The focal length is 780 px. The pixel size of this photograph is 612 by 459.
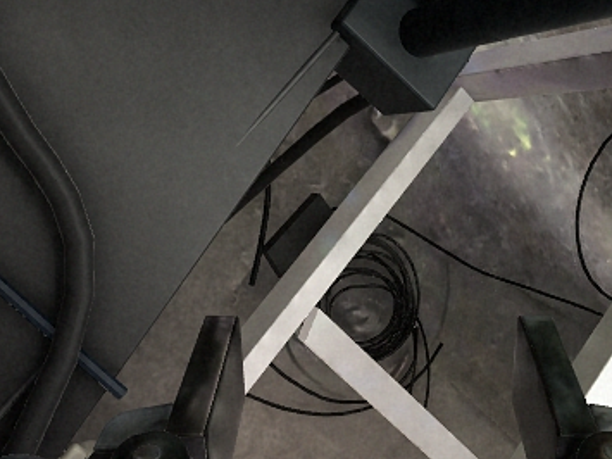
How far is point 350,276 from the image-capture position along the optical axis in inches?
47.82

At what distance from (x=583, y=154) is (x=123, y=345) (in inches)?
47.43

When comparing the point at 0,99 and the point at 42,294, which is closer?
the point at 0,99

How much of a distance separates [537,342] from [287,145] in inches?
40.18

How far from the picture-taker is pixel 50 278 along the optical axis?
1.076ft

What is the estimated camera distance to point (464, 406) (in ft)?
4.33

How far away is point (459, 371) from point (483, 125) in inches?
16.48

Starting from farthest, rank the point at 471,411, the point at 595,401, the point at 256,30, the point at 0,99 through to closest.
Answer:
the point at 471,411 → the point at 595,401 → the point at 256,30 → the point at 0,99

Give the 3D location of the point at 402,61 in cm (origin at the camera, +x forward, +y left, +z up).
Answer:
(36.9, -4.6, 8.0)

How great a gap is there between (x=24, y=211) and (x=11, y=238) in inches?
0.48

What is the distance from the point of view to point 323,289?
0.97m

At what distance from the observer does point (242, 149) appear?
13.96 inches

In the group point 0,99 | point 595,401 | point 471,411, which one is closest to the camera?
point 0,99

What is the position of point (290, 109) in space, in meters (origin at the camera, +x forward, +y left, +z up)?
(0.362, 0.007, 0.056)

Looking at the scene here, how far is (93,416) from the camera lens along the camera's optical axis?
42.50 inches

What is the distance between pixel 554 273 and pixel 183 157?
1.15m

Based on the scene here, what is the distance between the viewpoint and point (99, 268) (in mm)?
335

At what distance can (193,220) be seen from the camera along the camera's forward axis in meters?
0.35

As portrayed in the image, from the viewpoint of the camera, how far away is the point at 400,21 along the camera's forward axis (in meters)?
0.37

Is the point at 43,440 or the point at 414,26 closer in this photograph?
the point at 43,440

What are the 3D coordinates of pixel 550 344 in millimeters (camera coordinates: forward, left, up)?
(147, -47, -22)

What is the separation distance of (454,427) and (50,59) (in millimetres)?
1130

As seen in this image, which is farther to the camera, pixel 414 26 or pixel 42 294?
pixel 414 26
